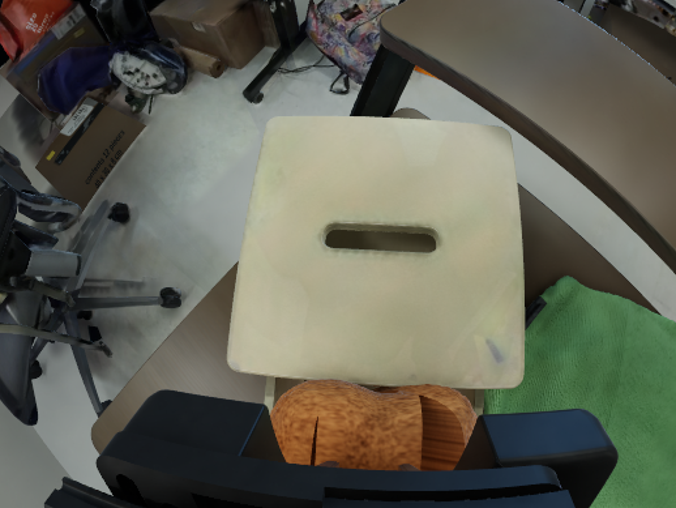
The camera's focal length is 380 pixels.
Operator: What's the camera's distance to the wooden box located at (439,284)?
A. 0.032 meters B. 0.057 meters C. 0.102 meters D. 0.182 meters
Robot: D
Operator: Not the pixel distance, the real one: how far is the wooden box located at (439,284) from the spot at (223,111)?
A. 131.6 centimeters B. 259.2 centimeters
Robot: A
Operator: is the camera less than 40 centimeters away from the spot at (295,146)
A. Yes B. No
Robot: A
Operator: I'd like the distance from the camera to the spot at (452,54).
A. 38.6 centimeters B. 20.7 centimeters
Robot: B
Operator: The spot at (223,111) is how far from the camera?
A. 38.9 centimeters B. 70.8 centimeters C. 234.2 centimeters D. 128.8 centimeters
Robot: D
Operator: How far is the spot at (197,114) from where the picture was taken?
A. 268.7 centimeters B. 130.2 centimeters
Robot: B
